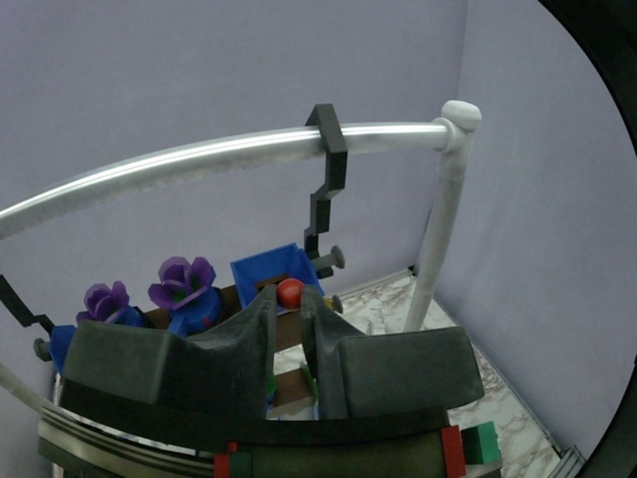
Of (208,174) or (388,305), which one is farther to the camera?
(388,305)

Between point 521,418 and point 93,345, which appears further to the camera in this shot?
point 521,418

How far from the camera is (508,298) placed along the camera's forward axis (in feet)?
1.765

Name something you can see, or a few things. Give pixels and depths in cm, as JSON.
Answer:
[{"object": "long black hook", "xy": [17, 312], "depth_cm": 10.7}, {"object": "purple toy plant", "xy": [197, 276], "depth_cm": 17.2}]

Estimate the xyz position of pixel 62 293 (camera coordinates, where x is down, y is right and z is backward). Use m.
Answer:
(0.119, -0.563, -0.414)

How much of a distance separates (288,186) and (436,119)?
367 millimetres

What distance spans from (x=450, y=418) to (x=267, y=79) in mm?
742

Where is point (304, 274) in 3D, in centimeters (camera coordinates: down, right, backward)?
(2.6, -1.0, -20.4)

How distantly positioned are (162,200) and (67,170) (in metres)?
0.188

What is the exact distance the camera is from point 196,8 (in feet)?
0.887

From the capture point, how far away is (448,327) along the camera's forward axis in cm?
3.7

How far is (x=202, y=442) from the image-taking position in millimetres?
25

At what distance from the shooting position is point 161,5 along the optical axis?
9.66 inches

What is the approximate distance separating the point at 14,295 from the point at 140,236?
14.00 inches

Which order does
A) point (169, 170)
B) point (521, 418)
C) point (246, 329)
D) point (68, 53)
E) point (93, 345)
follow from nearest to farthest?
point (93, 345)
point (246, 329)
point (169, 170)
point (68, 53)
point (521, 418)

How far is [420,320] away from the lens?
0.317 m

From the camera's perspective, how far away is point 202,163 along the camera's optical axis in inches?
4.72

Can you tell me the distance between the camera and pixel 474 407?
47.4 centimetres
